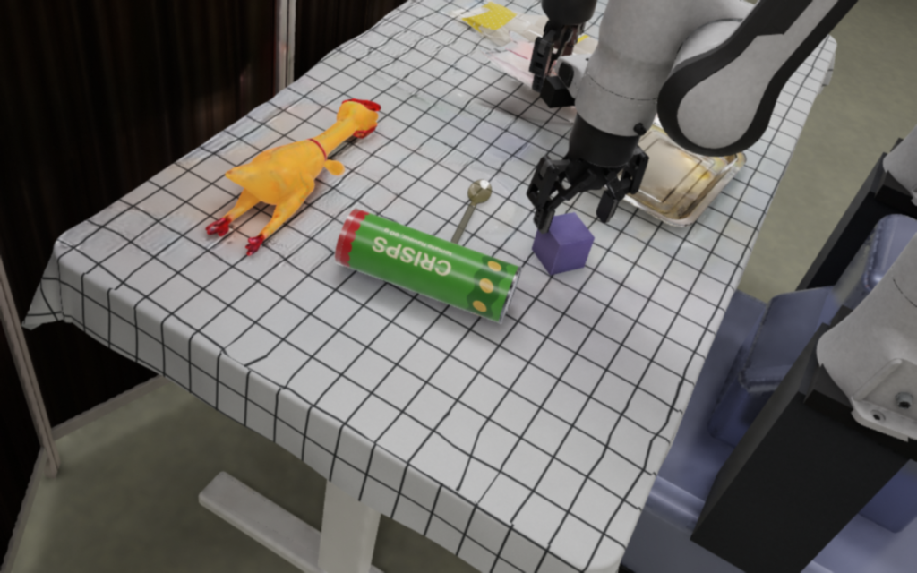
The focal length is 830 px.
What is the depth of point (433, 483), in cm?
80.6
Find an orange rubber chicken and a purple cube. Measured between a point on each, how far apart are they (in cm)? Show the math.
Orange rubber chicken: pixel (282, 188), depth ≈ 101.1 cm
Purple cube: pixel (570, 231), depth ≈ 102.9 cm
Offset across the image ≈ 35.5 cm
Depth offset = 102.9 − 101.1 = 1.8 cm
Total distance = √(offset across the image² + depth offset²) = √(35.5² + 1.8²) = 35.5 cm
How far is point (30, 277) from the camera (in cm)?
125.1
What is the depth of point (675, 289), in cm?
106.3
